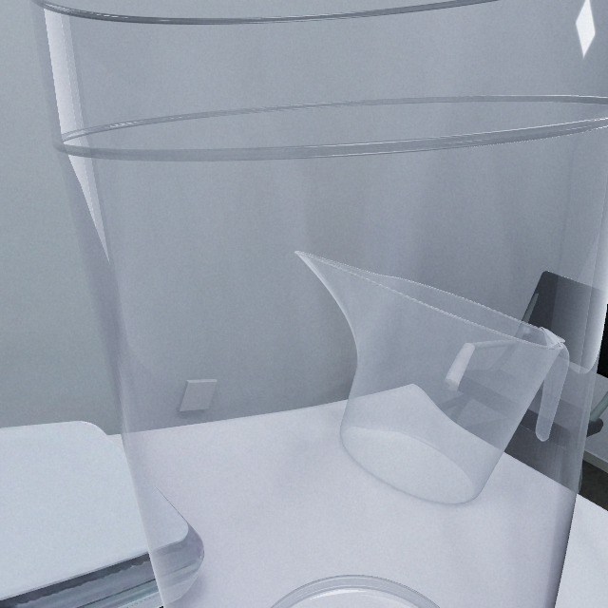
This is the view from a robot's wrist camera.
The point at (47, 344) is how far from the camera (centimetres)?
109.6 cm
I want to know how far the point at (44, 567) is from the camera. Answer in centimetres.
20.9 cm
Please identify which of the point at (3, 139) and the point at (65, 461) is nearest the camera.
the point at (65, 461)
